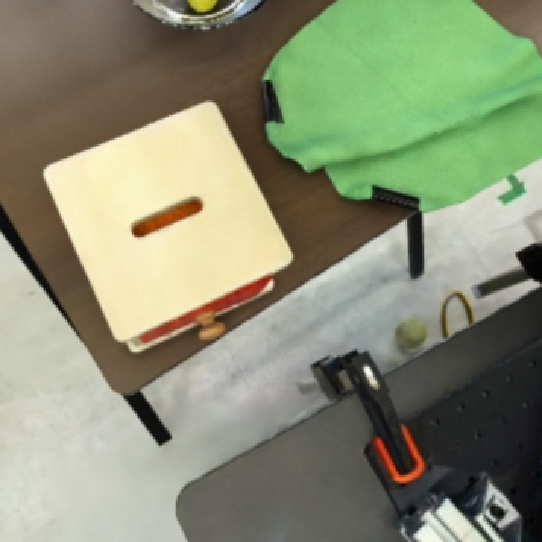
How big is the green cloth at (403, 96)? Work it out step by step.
Actual span ≈ 26.6 cm
Edge pixels: (306, 25), (511, 174)
Apparent span = √((511 − 306)² + (174 − 25)²) = 253 px
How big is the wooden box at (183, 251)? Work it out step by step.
Actual span ≈ 17.8 cm
Edge pixels: (130, 132), (220, 333)
Apparent span = √((220 − 130)² + (333 − 132)²) = 220 px
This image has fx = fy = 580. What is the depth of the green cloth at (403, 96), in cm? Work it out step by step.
Depth = focal length × actual span / apparent span = 580 × 26.6 / 253 = 61.0 cm
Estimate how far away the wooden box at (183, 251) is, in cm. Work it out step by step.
Depth = focal length × actual span / apparent span = 580 × 17.8 / 220 = 46.9 cm
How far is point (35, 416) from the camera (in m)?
1.170
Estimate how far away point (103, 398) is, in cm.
118.9
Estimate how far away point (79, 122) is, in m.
0.580
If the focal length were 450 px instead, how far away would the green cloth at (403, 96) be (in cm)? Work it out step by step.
Depth = focal length × actual span / apparent span = 450 × 26.6 / 253 = 47.3 cm
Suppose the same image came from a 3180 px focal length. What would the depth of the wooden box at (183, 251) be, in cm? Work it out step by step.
Depth = focal length × actual span / apparent span = 3180 × 17.8 / 220 = 257.3 cm
